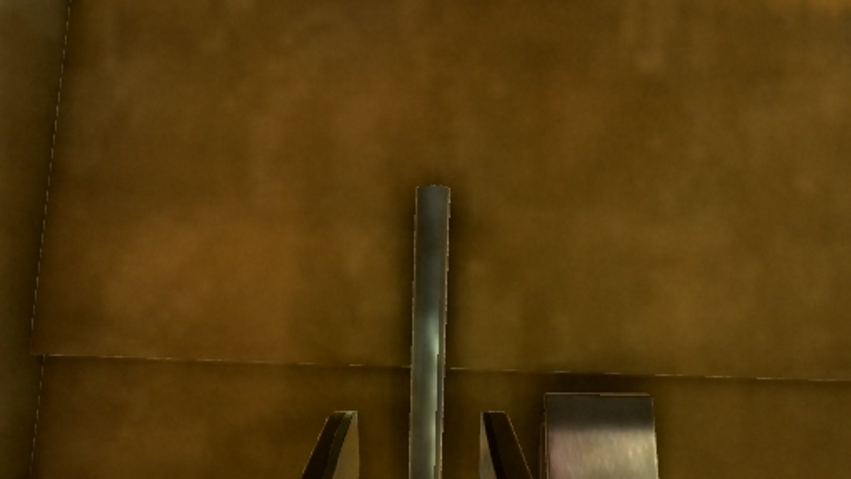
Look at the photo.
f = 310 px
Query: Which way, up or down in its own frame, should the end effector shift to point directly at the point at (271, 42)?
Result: In gripper coordinates, the vertical direction toward the point at (271, 42) is up.
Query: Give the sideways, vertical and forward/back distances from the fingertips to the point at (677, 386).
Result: Go 0.086 meters right, 0.003 meters up and 0.019 meters forward.
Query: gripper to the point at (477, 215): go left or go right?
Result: The answer is right.
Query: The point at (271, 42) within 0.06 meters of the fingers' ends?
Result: No
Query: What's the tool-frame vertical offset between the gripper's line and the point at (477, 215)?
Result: 0.059 meters up in the tool frame.
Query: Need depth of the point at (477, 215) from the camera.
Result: 0.099 meters or so.
